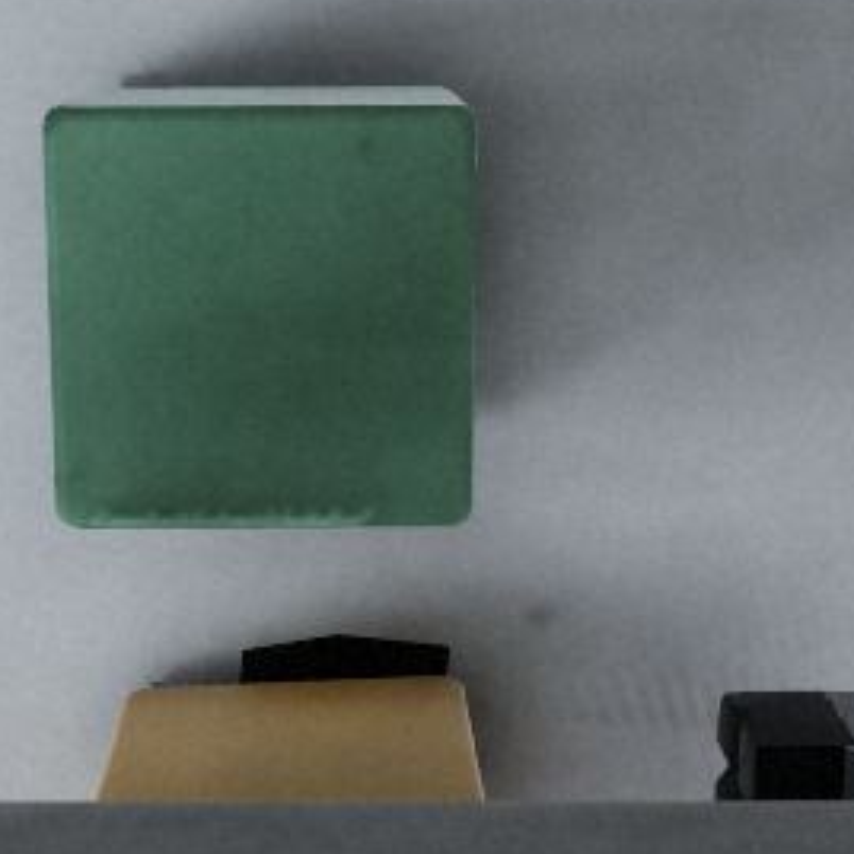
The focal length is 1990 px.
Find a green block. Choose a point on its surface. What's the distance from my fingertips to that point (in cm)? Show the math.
Where the fingertips would meet: pixel (339, 756), depth ≈ 20.1 cm
Green block: pixel (313, 227), depth ≈ 21.6 cm
Forward = object depth - fingertip depth = 21.6 - 20.1 = 1.5 cm
Right of the fingertips ≈ -0.3 cm
Down from the fingertips ≈ -5.5 cm
Distance = √(forward² + right² + down²) = √(1.5² + (-0.3)² + (-5.5)²) = 5.7 cm
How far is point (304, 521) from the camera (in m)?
0.22
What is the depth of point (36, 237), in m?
0.27
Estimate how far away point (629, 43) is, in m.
0.26
